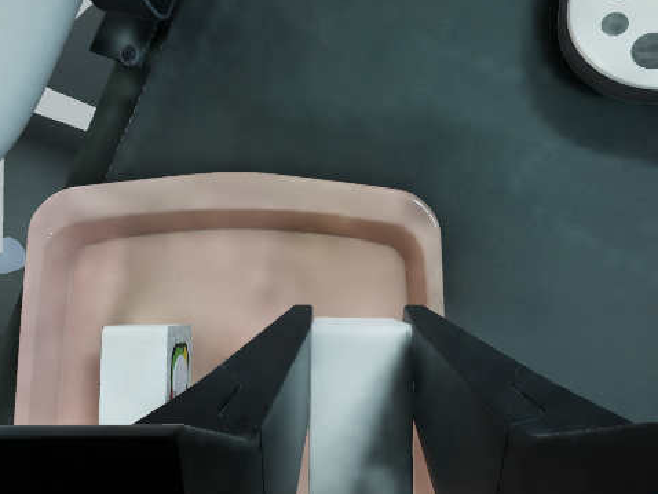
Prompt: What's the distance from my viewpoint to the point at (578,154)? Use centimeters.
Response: roughly 20.1 centimeters

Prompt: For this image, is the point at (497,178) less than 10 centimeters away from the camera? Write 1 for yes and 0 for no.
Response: 0

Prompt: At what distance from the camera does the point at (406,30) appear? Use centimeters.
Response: roughly 20.7 centimeters

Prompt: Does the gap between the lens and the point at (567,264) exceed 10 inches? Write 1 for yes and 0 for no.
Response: 0

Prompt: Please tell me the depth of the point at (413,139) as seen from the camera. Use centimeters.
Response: roughly 20.1 centimeters

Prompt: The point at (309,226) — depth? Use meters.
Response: roughly 0.188 meters

